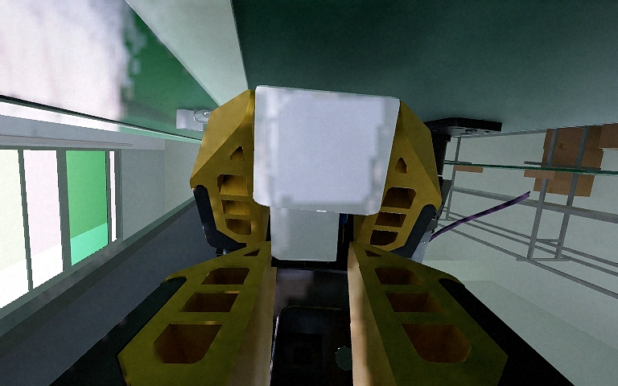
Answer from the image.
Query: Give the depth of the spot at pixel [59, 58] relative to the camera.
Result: 21.5cm
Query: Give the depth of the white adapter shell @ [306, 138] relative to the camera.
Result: 6.6cm
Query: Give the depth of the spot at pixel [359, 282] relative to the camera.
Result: 7.3cm
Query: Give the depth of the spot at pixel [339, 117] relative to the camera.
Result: 6.4cm
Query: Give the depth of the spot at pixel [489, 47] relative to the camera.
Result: 12.1cm
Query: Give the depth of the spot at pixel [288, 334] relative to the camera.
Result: 11.6cm
